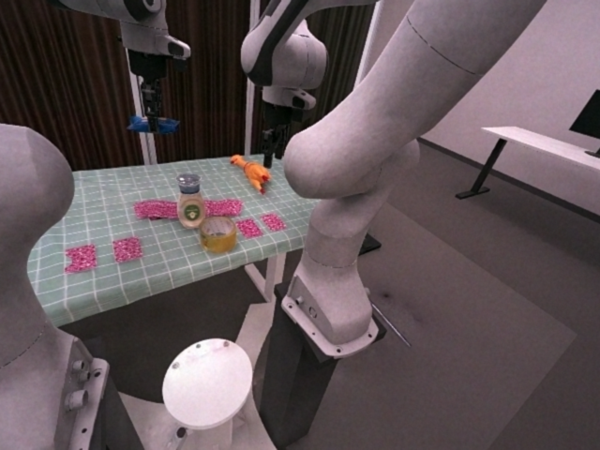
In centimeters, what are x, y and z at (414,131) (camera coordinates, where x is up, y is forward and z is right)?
(11.5, 34.3, 14.2)

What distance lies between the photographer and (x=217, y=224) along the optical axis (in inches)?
31.17

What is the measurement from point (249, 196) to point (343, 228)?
23.32 inches

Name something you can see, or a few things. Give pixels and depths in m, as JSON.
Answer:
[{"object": "yellow tape roll", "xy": [210, 225], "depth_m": 0.780}, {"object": "orange rubber chicken", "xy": [251, 169], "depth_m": 1.062}, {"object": "beige bottle", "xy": [190, 203], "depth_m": 0.765}, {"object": "pink card", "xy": [81, 261], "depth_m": 0.653}]

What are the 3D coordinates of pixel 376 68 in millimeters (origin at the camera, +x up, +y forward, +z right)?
(186, 331, 92)

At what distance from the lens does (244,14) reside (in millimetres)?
1208

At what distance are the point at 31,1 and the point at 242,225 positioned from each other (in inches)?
35.69

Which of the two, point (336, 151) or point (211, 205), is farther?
point (211, 205)

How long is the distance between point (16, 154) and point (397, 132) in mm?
377

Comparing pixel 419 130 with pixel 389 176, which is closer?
pixel 419 130

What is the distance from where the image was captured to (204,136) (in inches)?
53.06

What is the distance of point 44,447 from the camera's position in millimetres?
325

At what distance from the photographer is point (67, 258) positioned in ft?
2.143

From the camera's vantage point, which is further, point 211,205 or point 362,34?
point 362,34

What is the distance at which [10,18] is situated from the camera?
0.852 m

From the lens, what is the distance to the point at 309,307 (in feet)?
1.847

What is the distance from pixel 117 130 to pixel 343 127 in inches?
42.92

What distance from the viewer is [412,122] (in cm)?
33.0
